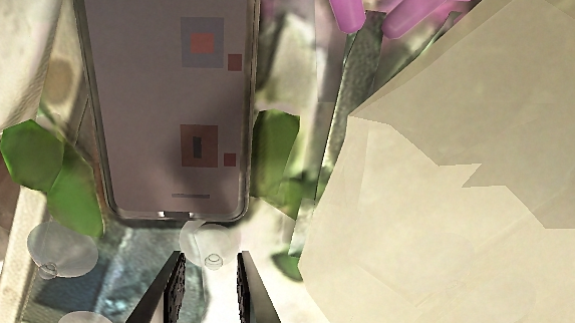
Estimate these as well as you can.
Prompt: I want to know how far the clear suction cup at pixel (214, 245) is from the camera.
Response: 6.7 inches

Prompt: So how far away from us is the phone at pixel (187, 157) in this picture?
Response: 5.8 inches

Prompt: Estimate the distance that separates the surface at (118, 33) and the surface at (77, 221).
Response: 4.2 inches

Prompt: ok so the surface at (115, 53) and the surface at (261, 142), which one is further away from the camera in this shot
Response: the surface at (261, 142)

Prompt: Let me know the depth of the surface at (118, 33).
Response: 4.8 inches

